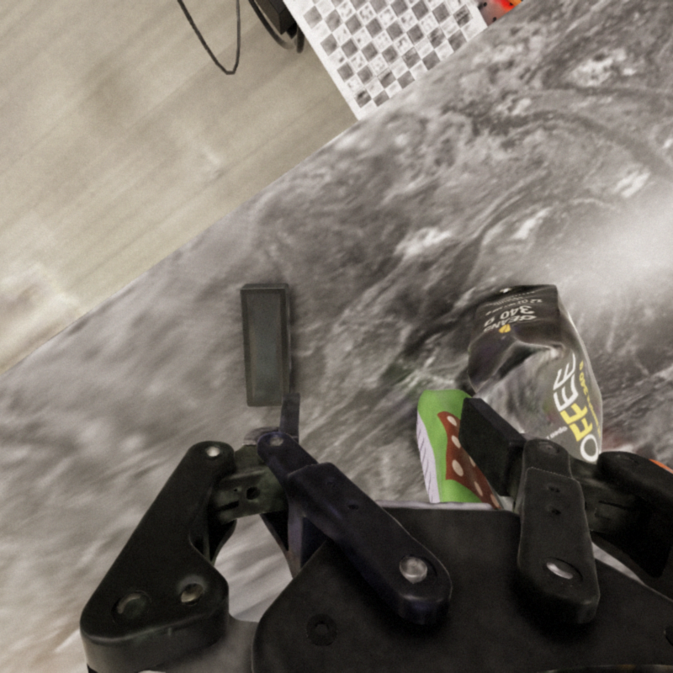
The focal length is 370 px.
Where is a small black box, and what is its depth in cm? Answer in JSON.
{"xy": [274, 326], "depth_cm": 34.9}
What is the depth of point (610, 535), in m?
0.11
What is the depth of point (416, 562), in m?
0.07
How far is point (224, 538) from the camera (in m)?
0.11
